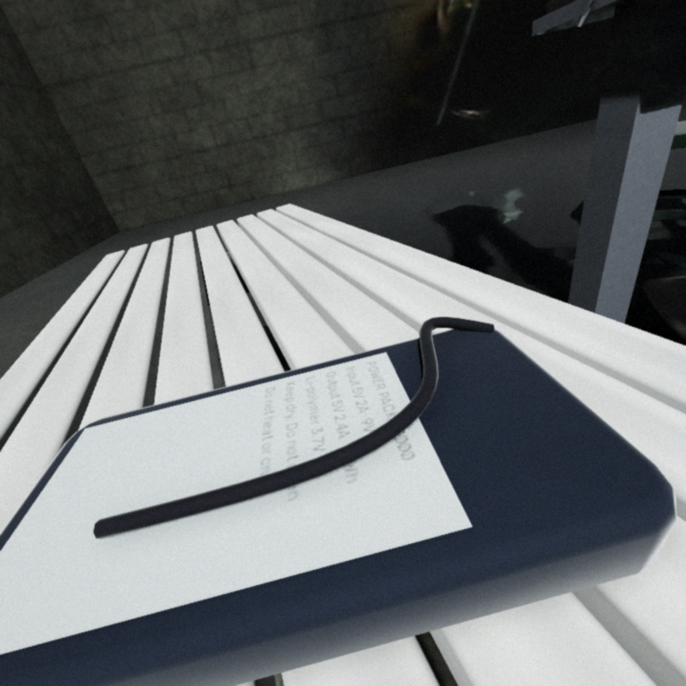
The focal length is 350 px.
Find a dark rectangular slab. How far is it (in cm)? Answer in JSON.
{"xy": [268, 487], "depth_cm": 7.2}
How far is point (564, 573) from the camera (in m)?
0.060
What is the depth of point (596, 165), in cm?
34.5
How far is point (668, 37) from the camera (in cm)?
27.0
